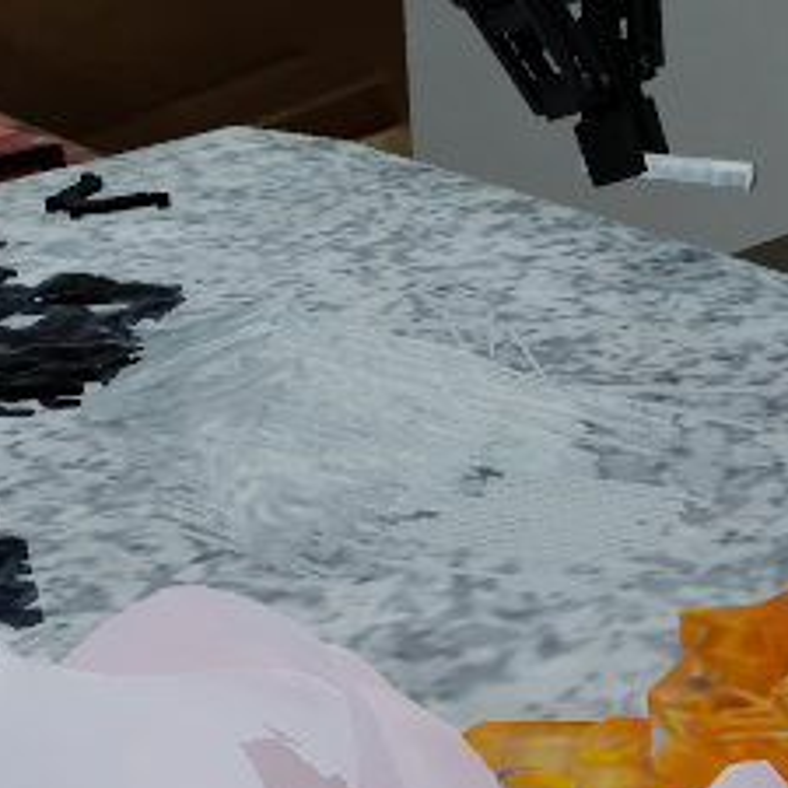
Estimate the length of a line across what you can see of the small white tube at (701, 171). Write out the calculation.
Actual size ~ 3.2 cm
Edge pixels: (648, 167), (756, 177)
Size in the image = sqrt((756 - 648)**2 + (177 - 167)**2) = 108 px
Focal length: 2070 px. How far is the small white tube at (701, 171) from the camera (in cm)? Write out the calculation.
Distance from the camera = focal length * actual size / size in the image = 2070 * 3.2 / 108 = 61.3 cm
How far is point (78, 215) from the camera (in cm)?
74.8
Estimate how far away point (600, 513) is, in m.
0.480
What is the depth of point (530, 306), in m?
0.619
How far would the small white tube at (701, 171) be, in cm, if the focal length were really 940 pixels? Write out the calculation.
Distance from the camera = focal length * actual size / size in the image = 940 * 3.2 / 108 = 27.9 cm
